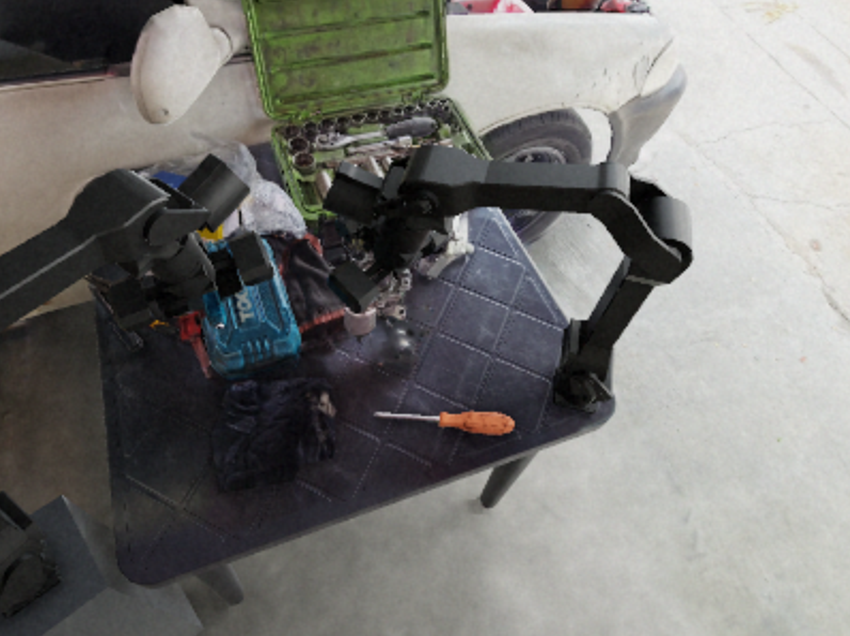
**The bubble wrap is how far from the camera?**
Approximately 0.968 metres

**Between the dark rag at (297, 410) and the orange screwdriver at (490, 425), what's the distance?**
Approximately 0.279 metres

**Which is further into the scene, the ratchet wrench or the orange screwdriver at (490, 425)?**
The ratchet wrench

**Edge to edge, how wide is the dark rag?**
Approximately 0.170 metres

